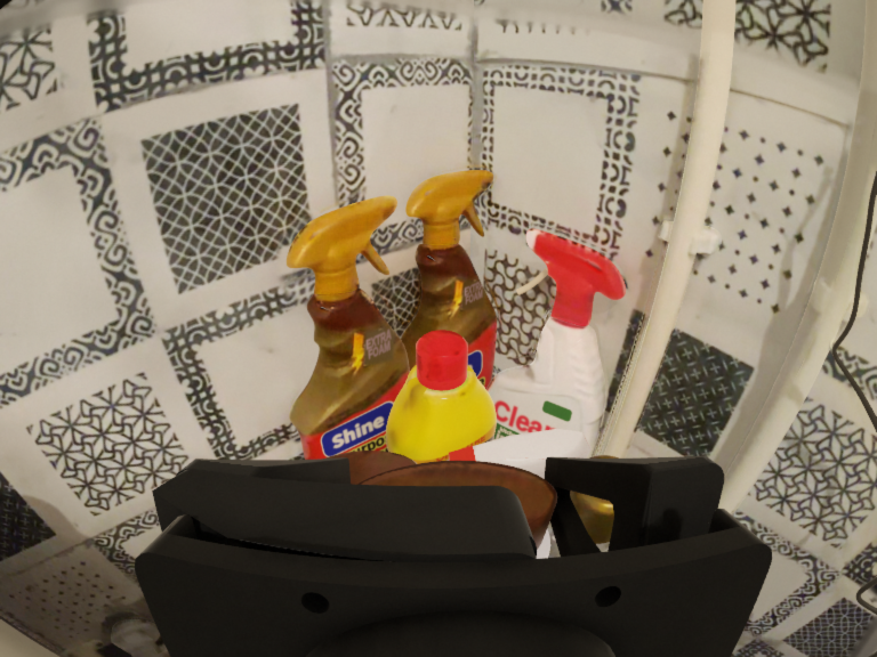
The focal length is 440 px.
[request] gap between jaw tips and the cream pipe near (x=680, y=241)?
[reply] 185 mm.
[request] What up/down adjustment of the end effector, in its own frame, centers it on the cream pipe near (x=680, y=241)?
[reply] Up 96 mm.
